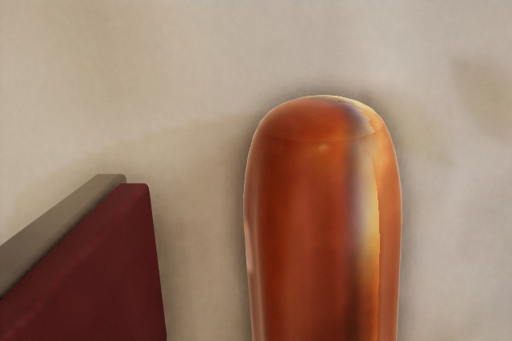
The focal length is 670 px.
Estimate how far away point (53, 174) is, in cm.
9.4
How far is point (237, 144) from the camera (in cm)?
9.0
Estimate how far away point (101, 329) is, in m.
0.062
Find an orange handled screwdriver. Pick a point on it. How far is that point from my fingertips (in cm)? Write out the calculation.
Where the fingertips would meet: pixel (340, 266), depth: about 7.8 cm
Orange handled screwdriver: pixel (300, 233), depth: about 7.4 cm
Ahead = object depth - fingertip depth = 7.4 - 7.8 = -0.4 cm
Right of the fingertips: about -0.5 cm
Down from the fingertips: about -0.4 cm
Distance = sqrt(ahead^2 + right^2 + down^2) = sqrt((-0.4)^2 + (-0.5)^2 + (-0.4)^2) = 0.8 cm
